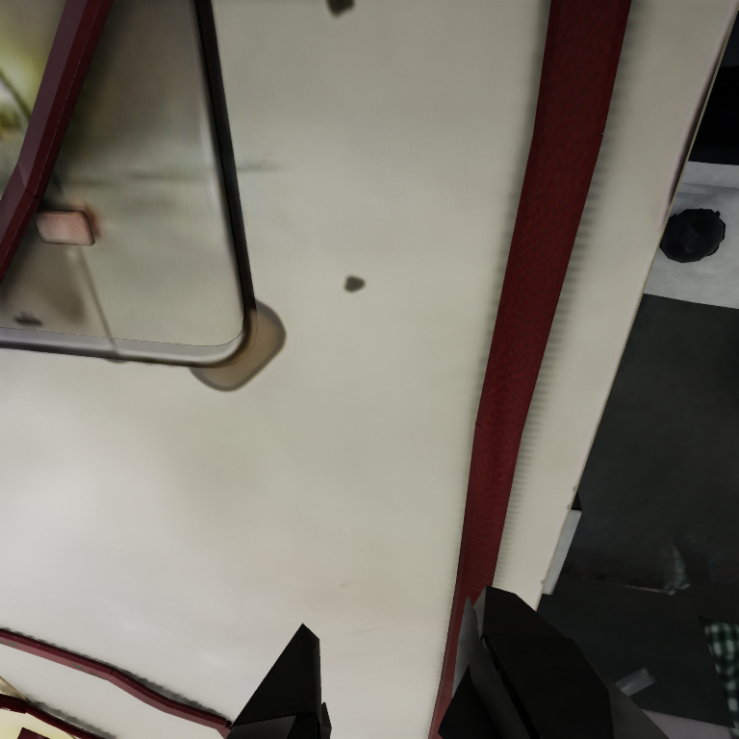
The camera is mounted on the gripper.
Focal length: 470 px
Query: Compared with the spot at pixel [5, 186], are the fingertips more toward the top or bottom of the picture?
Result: bottom
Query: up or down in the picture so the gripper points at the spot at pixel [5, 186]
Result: up
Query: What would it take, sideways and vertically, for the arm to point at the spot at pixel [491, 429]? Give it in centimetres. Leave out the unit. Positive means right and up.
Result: (+3.8, +1.0)
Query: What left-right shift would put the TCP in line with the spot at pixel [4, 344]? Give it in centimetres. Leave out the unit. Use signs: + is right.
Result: -14.3
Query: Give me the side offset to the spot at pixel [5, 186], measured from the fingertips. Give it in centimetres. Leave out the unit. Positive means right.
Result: -11.4
